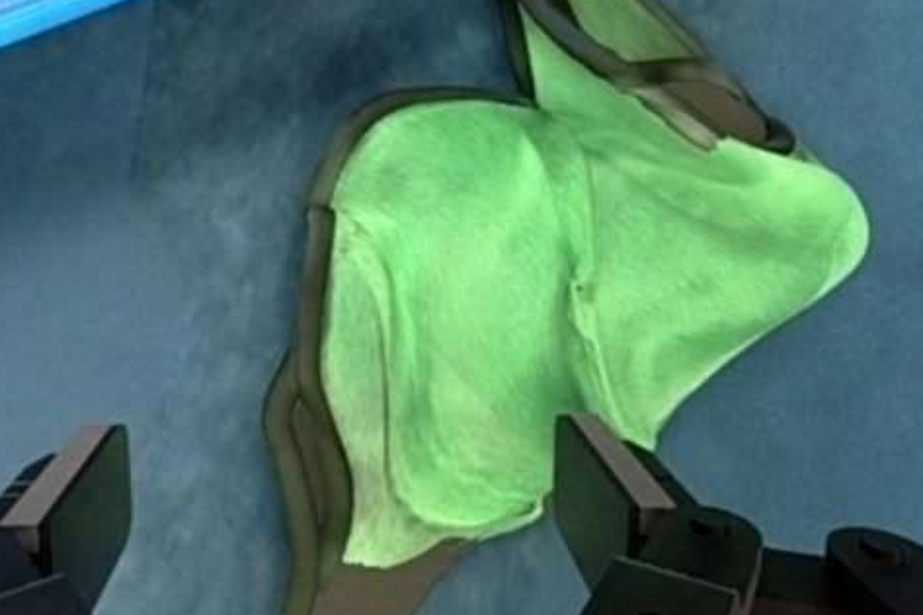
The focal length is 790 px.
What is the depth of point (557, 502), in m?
0.144
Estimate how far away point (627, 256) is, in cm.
25.1
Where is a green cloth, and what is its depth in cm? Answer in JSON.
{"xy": [430, 235], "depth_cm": 23.0}
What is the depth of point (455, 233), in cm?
22.9
